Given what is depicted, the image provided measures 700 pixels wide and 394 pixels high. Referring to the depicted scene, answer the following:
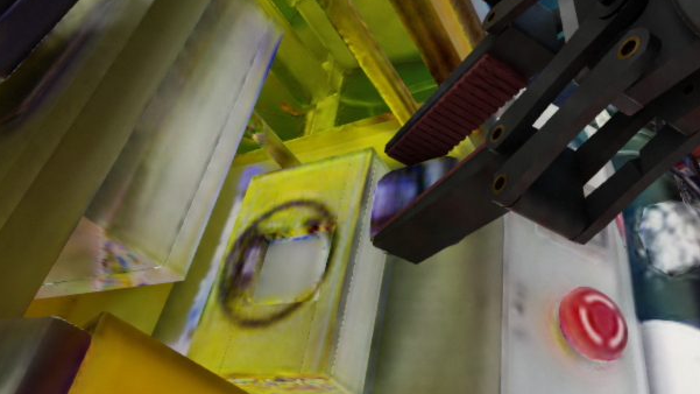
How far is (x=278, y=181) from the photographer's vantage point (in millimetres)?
364

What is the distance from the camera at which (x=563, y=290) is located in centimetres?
31.6

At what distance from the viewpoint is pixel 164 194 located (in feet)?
0.642

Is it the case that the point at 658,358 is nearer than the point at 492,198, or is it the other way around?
the point at 492,198

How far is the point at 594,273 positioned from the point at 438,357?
0.399 feet

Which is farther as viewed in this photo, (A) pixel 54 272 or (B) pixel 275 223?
(B) pixel 275 223

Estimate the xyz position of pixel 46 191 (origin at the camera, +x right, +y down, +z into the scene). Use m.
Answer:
(-0.079, -0.001, 0.140)

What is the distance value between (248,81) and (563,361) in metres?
0.217

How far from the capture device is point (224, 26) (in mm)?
239

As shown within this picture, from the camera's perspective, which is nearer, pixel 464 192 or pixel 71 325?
pixel 71 325

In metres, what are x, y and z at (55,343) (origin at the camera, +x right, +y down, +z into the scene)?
(-0.047, 0.023, 0.086)

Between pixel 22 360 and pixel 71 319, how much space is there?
0.305m

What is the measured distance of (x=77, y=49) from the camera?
0.642 feet

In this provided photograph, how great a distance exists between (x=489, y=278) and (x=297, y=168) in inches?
5.60

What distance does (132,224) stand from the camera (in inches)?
7.17

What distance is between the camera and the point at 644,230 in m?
0.415

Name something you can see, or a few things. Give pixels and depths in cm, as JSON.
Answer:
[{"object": "crumpled ball", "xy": [690, 245], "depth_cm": 38.6}, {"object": "red stop button", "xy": [586, 332], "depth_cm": 27.8}]

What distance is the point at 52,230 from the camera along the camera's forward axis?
0.136m
